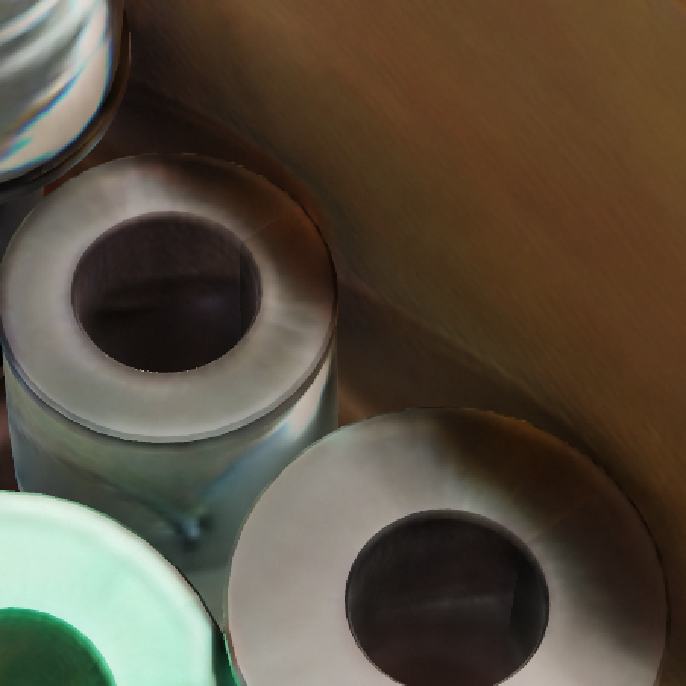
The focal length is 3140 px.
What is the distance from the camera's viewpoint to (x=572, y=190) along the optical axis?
13.72 inches

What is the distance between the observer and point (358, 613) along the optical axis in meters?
0.393

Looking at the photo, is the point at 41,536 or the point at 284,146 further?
the point at 284,146

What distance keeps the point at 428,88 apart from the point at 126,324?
77mm

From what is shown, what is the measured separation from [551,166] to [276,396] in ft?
0.190

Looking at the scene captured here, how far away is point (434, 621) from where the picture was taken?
1.341ft

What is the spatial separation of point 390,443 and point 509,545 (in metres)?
0.019

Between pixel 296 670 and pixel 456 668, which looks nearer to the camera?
pixel 296 670

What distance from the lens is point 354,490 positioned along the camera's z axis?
0.383 meters

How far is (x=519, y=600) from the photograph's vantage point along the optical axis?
39.0 centimetres

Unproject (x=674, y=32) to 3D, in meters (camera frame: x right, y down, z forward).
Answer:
(0.032, -0.030, 0.306)

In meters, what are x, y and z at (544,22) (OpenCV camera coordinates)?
(0.021, -0.033, 0.327)

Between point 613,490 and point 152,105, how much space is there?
9.2cm

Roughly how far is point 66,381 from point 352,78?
0.173ft

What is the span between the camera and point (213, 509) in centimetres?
40.3

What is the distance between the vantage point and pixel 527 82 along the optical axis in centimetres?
34.0

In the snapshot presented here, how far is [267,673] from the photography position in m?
0.371

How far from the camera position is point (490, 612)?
0.401 metres

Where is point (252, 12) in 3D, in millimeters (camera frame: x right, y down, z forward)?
(-11, -41, 389)

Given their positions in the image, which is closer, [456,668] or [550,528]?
[550,528]

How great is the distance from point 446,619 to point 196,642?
4.1 centimetres
